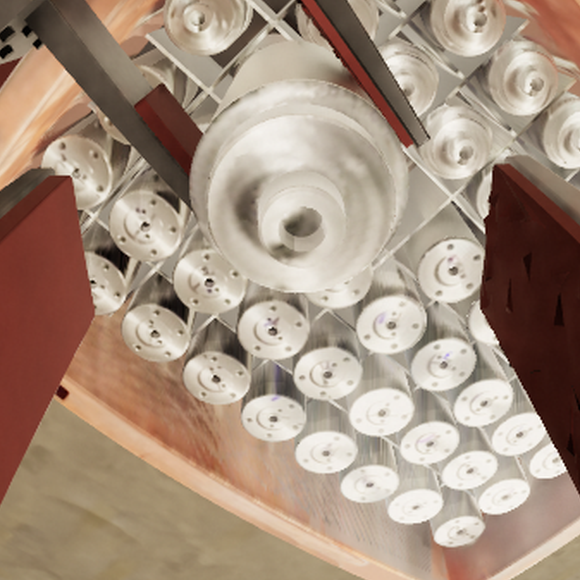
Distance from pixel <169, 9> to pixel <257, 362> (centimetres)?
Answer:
21.0
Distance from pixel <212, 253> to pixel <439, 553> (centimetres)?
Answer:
30.7
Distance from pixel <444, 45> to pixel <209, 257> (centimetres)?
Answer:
15.7
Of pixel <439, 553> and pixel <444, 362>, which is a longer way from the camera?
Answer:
pixel <439, 553>
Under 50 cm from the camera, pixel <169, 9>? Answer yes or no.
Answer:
yes
